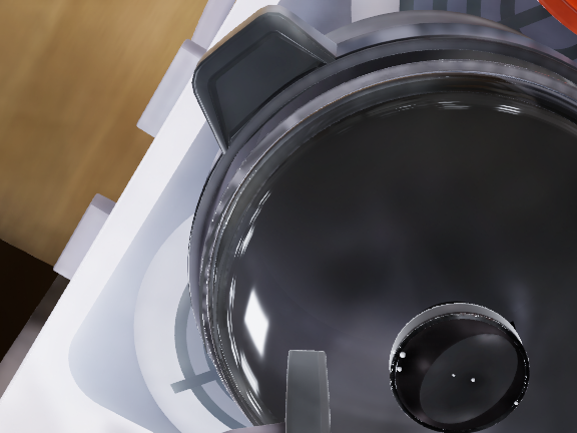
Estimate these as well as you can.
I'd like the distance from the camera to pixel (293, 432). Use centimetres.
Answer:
13.1
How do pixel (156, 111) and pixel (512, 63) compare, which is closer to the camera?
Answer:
pixel (512, 63)
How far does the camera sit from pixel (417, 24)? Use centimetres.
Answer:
20.2
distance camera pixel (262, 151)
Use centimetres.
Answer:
20.0
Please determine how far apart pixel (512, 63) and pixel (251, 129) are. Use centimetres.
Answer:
8.9
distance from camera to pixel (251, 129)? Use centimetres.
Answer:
19.9
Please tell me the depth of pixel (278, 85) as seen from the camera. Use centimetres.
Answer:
19.9
